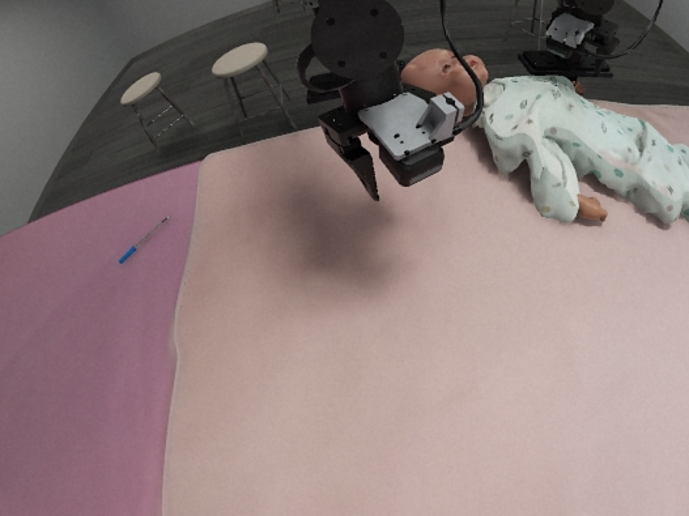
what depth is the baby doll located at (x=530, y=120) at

374 mm

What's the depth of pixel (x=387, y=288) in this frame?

396 mm

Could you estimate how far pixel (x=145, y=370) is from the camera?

412 mm

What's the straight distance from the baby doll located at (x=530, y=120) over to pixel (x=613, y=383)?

333 mm

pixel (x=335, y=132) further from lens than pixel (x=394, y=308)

No

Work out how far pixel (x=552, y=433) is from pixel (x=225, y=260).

460 mm

